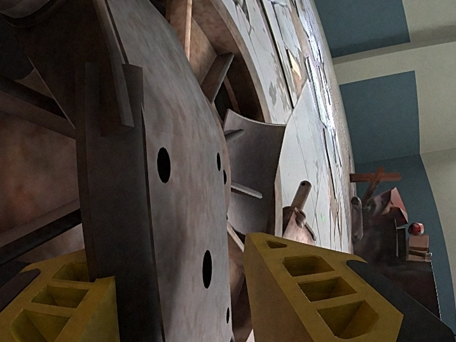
<question>How far in front of the end effector tip, along its axis, is the spot at pixel (194, 27)? Round it. Write numbers in words.</question>
<answer>Seven inches</answer>
<question>How far in front of the end effector tip, along its axis, is the spot at pixel (227, 39)? Round it. Write numbers in words.</question>
<answer>Seven inches</answer>
<question>I'd like the distance from the camera to the spot at pixel (23, 20). Round it. Write numbers in words.</question>
<answer>Three inches</answer>
<question>Do you need to move left to be aligned with the spot at pixel (227, 39)? Yes or no?</question>
<answer>No</answer>
<question>aligned with the spot at pixel (23, 20) within 1.5 inches? Yes or no?</question>
<answer>No</answer>
<question>Tell me how to nudge the arm so it's aiming right at the spot at pixel (194, 27). Round it. Write numbers in words.</question>
<answer>Zero inches right, two inches up</answer>
